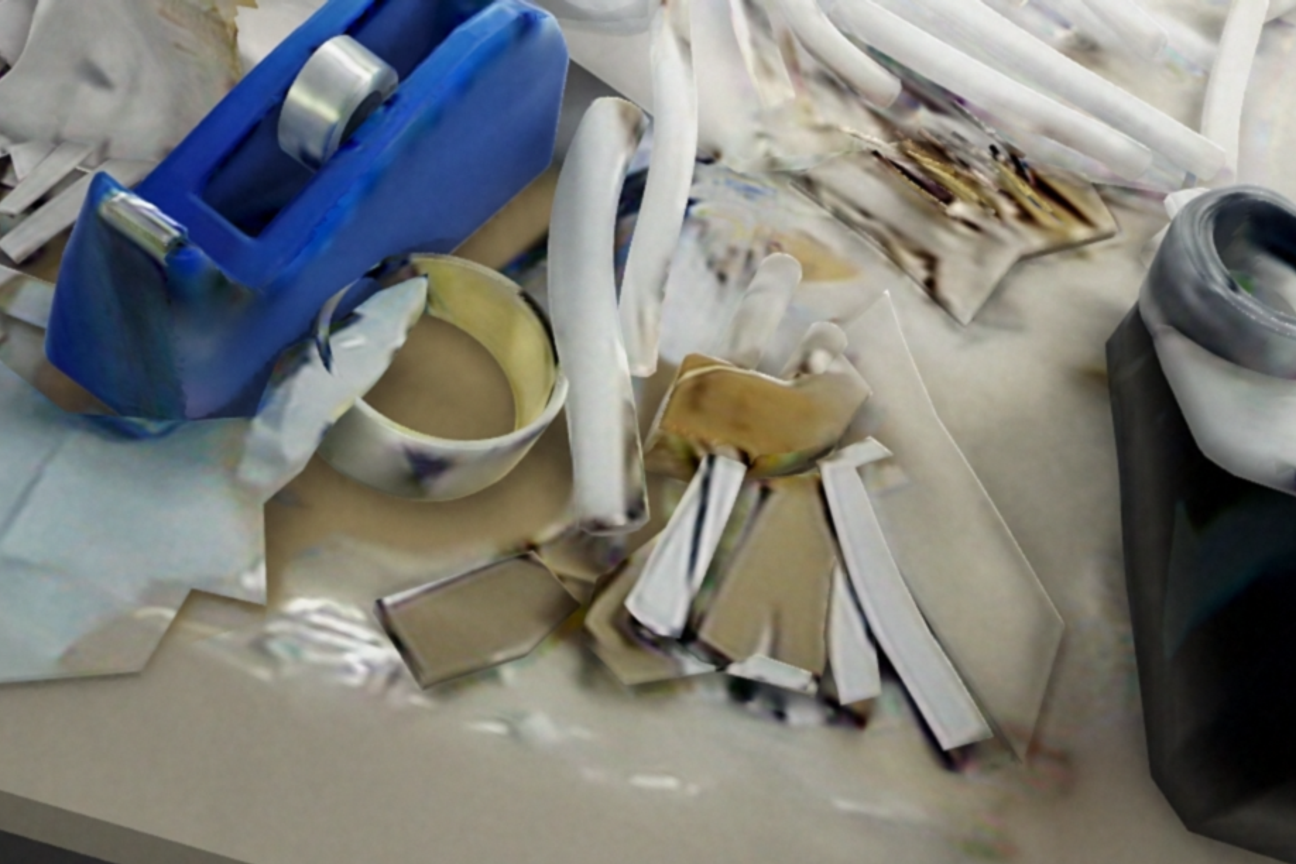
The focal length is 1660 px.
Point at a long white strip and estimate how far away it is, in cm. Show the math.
Pixel: (898, 613)
Edge pixels: (847, 447), (954, 747)
Size in the image = √((954 − 847)² + (747 − 447)²) = 319 px
True size ≈ 12.2 cm
Distance from the camera = focal length × true size ÷ size in the image = 1660 × 12.2 ÷ 319 = 63.5 cm
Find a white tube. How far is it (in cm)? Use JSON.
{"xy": [1176, 148], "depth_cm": 74.2}
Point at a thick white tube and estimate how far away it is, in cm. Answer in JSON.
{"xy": [612, 154], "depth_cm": 65.1}
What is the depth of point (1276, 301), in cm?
61.2
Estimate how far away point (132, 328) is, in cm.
56.8
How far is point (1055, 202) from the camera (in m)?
0.752
